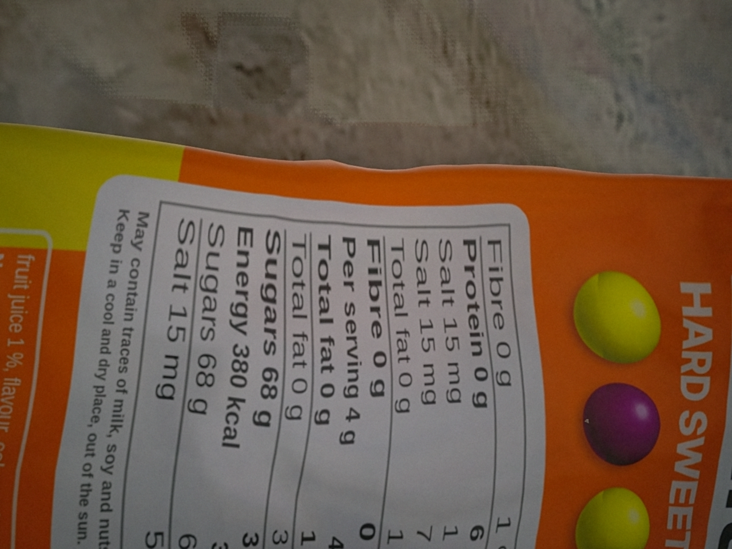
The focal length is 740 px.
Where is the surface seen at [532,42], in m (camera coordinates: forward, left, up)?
(0.145, -0.033, 0.045)

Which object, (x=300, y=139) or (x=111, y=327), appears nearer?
(x=111, y=327)

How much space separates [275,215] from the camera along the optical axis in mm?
89

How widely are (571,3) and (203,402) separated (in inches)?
4.27

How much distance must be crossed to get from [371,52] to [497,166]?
2.09 inches

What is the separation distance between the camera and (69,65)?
0.14 m

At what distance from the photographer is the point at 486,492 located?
0.09 m

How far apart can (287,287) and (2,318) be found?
0.03 metres

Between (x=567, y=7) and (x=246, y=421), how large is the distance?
106 millimetres

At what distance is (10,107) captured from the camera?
136mm

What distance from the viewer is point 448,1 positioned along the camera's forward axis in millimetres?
141

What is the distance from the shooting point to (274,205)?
3.52 inches

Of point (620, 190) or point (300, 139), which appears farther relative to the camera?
point (300, 139)

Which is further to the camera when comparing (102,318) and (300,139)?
(300,139)

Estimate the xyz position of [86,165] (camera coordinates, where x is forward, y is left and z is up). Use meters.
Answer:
(0.085, 0.032, 0.012)

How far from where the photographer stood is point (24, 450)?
0.255 ft

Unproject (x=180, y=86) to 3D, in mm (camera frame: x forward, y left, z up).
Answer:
(139, 35, 35)

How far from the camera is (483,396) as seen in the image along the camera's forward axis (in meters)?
0.09

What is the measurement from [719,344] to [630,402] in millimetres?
14

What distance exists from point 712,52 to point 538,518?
0.354 feet

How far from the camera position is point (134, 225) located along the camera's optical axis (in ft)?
0.28
